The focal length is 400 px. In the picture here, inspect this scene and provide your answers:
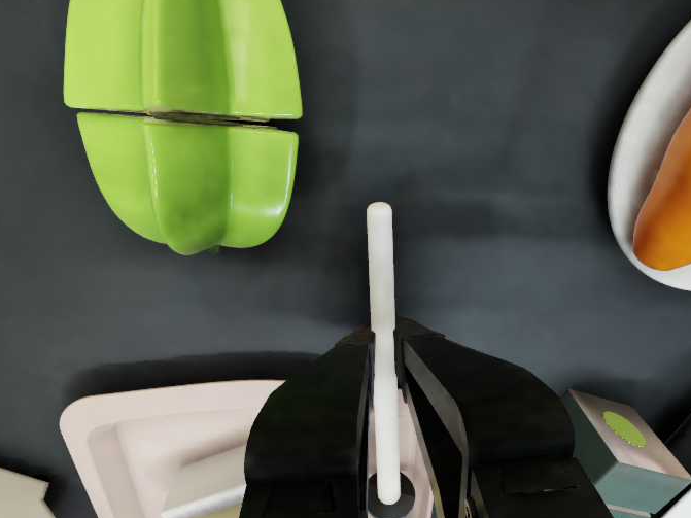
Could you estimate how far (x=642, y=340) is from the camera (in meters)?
0.16

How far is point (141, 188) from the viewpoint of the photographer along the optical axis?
9.5cm

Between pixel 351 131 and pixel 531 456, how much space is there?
0.313 ft

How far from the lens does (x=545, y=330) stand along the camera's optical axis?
0.503ft

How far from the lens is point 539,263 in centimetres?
14.0

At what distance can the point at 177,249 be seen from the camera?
91 mm

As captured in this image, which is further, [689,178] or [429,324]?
[429,324]

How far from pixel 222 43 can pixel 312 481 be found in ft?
0.28

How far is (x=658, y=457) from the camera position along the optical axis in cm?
14.4

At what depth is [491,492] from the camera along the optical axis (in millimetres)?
63

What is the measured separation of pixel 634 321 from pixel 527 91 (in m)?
0.10

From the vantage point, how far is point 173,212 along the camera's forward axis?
3.33 inches

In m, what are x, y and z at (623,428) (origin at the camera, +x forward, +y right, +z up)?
(0.152, 0.113, -0.069)

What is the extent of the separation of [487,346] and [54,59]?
0.17m

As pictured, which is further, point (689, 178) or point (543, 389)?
point (689, 178)

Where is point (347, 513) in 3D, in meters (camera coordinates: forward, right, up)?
(0.062, 0.000, -0.041)

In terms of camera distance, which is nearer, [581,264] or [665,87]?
[665,87]
